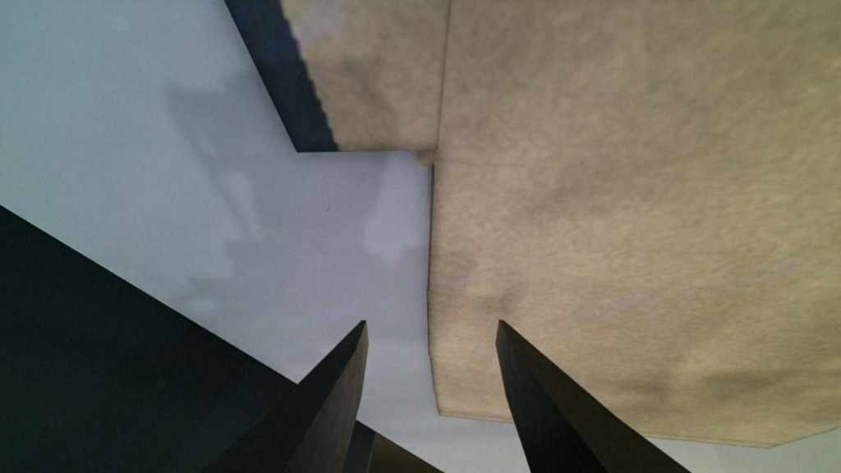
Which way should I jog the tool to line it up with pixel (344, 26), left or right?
Left
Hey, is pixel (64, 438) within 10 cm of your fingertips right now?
No
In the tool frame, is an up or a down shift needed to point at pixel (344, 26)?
Up
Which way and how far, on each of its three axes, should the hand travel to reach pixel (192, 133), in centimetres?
8.9 cm to the left, 5.9 cm up and 4.1 cm forward
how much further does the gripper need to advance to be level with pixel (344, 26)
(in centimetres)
1.8 cm
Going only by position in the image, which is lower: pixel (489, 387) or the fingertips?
Pixel (489, 387)
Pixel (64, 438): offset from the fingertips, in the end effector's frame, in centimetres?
23.9 cm to the left, 13.0 cm down and 4.3 cm forward
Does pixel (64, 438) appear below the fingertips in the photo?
Yes
